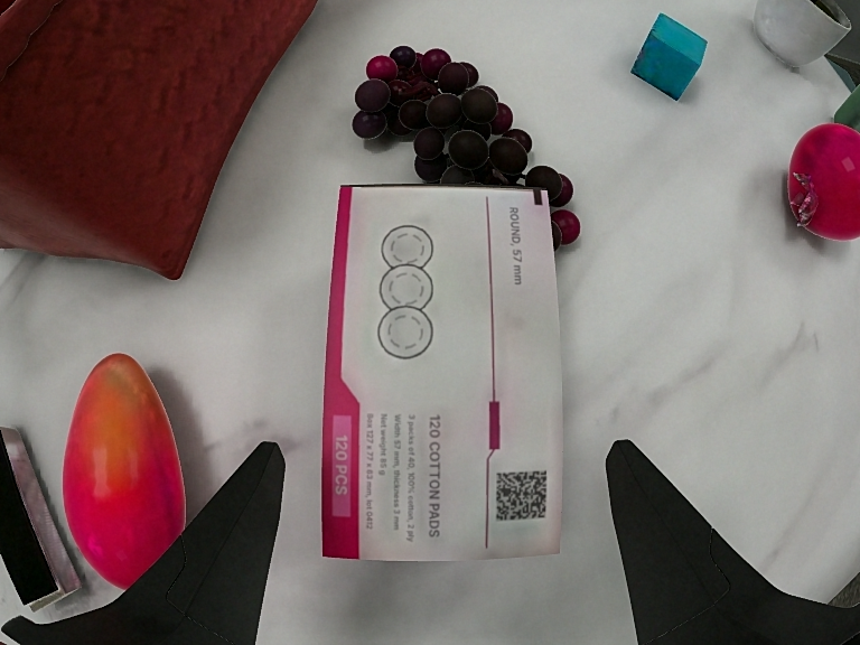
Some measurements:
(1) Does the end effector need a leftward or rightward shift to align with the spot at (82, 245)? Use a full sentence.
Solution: In this image, the spot at (82, 245) sits on the gripper's left.
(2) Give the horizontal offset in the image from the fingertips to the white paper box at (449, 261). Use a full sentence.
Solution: To be in line with the white paper box, the fingertips should slide 0.002 m to the right.
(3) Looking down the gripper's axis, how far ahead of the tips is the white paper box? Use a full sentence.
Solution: Counting only the direction the gripper points, the white paper box is ahead of the jaw tips by 0.063 m.
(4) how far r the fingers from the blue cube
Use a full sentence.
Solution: The distance from the fingertips to the blue cube is 0.291 m.
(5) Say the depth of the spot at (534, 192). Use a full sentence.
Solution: From where the picture was taken, the spot at (534, 192) is about 0.147 m away.
